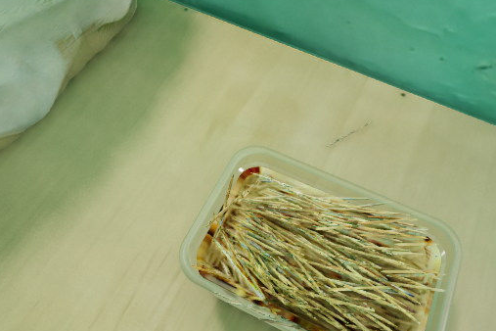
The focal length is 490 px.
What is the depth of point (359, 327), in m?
0.307
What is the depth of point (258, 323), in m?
0.377
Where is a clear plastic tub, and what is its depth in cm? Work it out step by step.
Pixel: (188, 254)
Opposite edges: (203, 205), (449, 317)
Size in the image = sqrt((449 - 203)**2 + (317 - 205)**2) = 270 px
True size ~ 17.8 cm
Distance from the camera = focal length * true size / size in the image = 490 * 17.8 / 270 = 32.3 cm
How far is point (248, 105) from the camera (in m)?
0.499
